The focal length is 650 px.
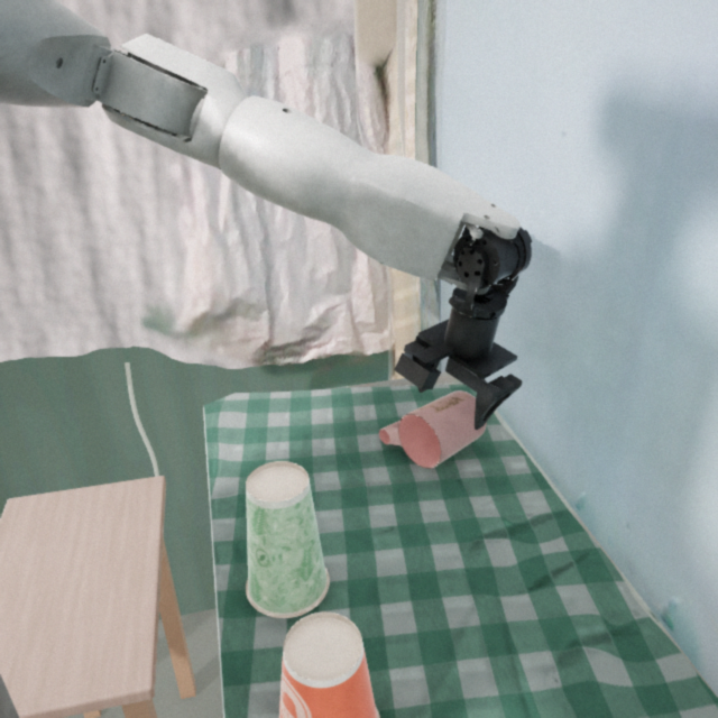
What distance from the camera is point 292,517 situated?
0.59 m

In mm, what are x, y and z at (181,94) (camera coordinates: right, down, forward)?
(-197, -293, 716)

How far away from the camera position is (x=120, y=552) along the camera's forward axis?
98.6 cm

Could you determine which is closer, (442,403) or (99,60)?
(99,60)

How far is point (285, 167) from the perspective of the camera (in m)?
0.69

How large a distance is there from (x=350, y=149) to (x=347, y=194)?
5.1 cm

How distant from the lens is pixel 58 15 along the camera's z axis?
603mm

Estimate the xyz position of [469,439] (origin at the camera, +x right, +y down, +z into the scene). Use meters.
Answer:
(0.143, 0.104, 0.837)

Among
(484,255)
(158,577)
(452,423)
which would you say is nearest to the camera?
(484,255)

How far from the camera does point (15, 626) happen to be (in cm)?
87.2

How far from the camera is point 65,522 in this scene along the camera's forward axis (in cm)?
104.6

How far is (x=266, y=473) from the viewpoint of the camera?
62.5 centimetres

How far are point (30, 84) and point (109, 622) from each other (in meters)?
0.67

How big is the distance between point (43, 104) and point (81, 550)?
0.66 meters

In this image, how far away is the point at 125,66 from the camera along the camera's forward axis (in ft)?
2.28

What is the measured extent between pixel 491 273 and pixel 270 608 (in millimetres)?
408

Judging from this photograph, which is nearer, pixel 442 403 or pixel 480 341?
pixel 480 341
